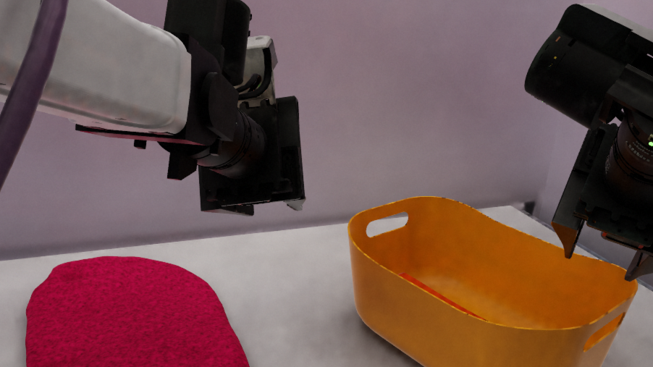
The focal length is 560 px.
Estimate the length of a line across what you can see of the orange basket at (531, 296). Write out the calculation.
Physical size ≈ 28.4 cm
Edges: (350, 255), (605, 357)
Size in the image = √((605 - 350)² + (357 - 255)²) = 275 px
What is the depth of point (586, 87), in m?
0.372
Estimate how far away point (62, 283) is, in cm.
68.9
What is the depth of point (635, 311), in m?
0.771
